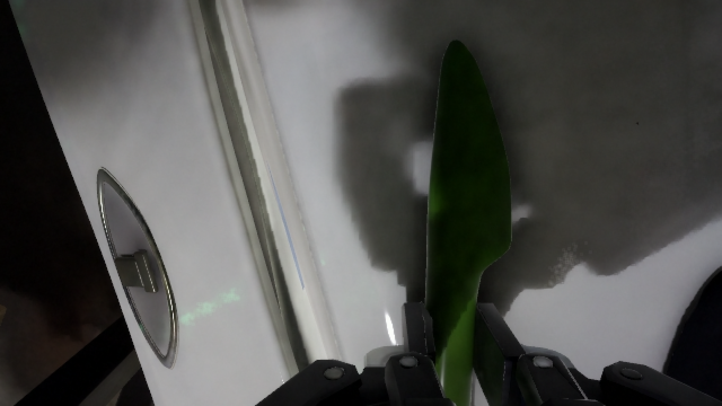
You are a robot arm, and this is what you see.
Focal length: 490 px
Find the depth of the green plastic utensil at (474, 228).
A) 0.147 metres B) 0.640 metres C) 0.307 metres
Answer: A) 0.147 metres
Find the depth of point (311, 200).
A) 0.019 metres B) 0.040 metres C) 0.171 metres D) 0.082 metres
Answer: C) 0.171 metres
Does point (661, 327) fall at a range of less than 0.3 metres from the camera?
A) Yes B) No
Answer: A) Yes
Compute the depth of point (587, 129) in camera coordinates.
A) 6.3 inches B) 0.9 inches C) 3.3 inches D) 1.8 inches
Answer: A) 6.3 inches
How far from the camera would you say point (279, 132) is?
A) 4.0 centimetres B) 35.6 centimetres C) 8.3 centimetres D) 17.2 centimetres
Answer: D) 17.2 centimetres
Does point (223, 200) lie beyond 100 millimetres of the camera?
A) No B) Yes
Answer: B) Yes
